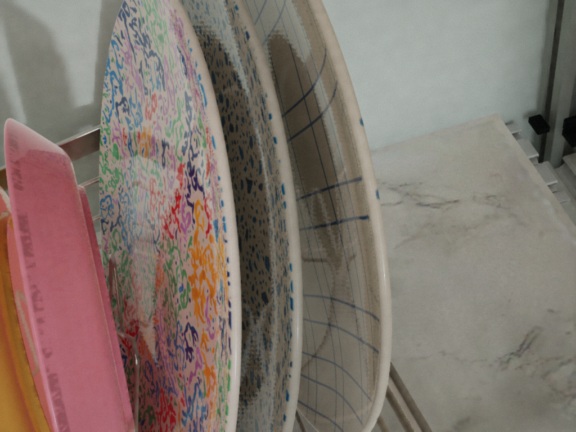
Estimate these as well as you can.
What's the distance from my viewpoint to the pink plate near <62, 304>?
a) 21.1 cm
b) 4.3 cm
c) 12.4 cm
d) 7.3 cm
a)

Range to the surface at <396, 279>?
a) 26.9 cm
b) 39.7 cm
b)

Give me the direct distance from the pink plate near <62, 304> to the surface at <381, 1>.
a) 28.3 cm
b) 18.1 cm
a)

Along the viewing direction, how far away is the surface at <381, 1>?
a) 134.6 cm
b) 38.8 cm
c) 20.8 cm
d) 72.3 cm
b)

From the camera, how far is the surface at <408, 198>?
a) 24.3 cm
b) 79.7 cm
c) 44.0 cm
c)

